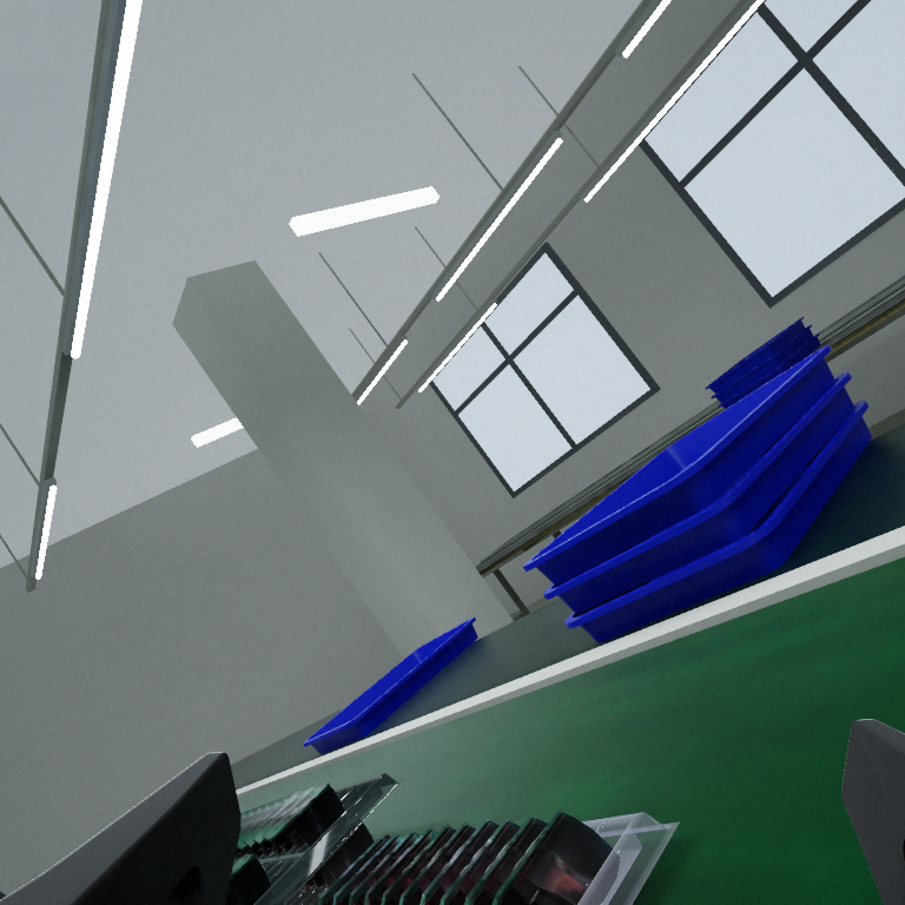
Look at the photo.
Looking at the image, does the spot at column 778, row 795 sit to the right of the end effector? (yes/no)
yes

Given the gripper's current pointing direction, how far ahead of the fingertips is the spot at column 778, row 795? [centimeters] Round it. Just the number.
24

